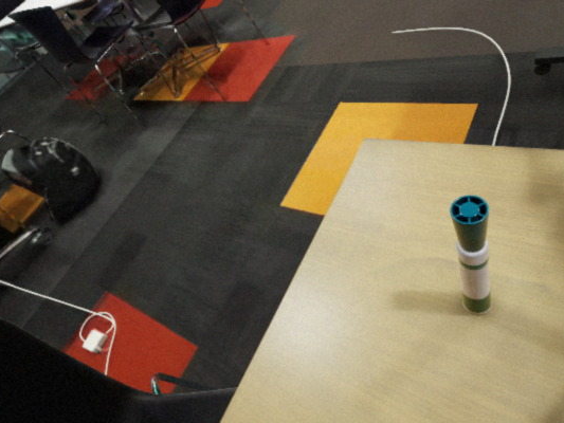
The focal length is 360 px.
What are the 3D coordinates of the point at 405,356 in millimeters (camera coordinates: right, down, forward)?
(96, 112, 270)

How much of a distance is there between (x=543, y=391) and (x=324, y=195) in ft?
3.907

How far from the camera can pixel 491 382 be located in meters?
0.237

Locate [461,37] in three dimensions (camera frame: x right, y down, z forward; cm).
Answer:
(81.9, -79.3, 157.5)

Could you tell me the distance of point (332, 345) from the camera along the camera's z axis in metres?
0.301

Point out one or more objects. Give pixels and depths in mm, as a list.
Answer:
- marker (479,268): 206 mm

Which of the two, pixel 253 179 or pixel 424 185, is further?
pixel 253 179

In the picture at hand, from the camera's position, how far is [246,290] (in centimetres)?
130.5

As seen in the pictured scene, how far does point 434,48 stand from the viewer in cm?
161.7

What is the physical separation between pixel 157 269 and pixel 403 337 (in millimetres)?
1457

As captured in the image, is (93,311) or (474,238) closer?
(474,238)

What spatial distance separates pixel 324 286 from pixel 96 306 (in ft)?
5.155

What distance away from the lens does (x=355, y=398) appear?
10.64 inches

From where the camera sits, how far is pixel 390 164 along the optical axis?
1.263 ft

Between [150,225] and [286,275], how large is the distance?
0.848 meters

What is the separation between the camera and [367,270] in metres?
0.326

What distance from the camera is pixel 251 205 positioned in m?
1.549

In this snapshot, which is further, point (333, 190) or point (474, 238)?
point (333, 190)
